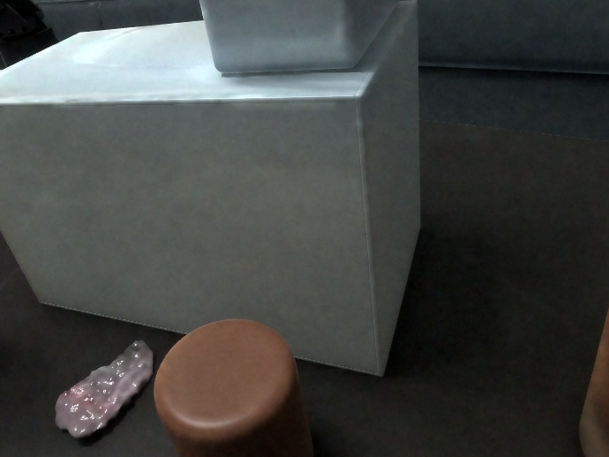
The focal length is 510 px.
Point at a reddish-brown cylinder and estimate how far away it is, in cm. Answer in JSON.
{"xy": [252, 431], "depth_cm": 13.7}
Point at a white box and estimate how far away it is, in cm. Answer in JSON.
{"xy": [253, 161], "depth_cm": 16.4}
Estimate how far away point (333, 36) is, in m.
0.149
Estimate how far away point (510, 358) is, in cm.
19.5
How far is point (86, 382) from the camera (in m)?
0.219
